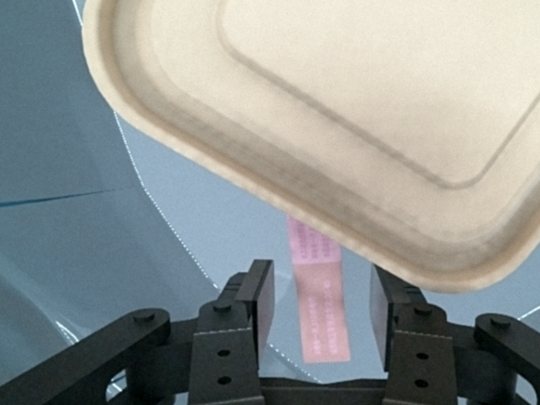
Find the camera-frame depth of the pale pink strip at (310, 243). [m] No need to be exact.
0.16m.
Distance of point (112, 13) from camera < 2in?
No
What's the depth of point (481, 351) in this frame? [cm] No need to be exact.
It's 10cm away.
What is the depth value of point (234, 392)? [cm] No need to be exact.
Roughly 8cm from the viewpoint.
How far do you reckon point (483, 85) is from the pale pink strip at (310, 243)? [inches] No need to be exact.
My estimate is 3in.
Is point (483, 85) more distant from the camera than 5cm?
Yes
